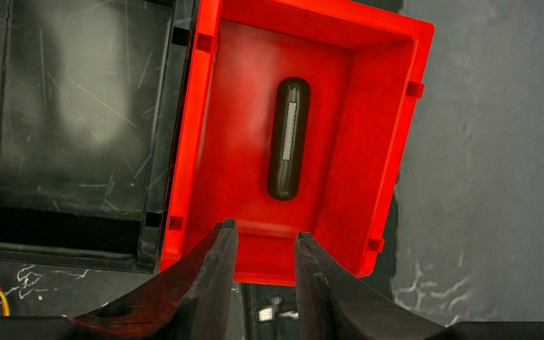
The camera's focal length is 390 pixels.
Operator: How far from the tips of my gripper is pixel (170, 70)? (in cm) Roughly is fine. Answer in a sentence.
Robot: Measured from the fingertips, pixel (170, 70) is 9 centimeters away.
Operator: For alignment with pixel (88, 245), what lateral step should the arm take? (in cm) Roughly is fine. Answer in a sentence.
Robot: In the left-right direction, pixel (88, 245) is displaced from the claw by 11 centimeters to the left.
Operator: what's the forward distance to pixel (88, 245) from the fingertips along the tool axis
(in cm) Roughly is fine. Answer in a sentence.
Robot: Only counting the approach direction, pixel (88, 245) is forward of the fingertip plane by 4 centimeters.
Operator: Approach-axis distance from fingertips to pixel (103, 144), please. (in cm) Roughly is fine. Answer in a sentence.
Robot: The approach depth from the fingertips to pixel (103, 144) is about 10 centimeters.
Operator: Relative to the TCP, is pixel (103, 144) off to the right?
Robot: nope
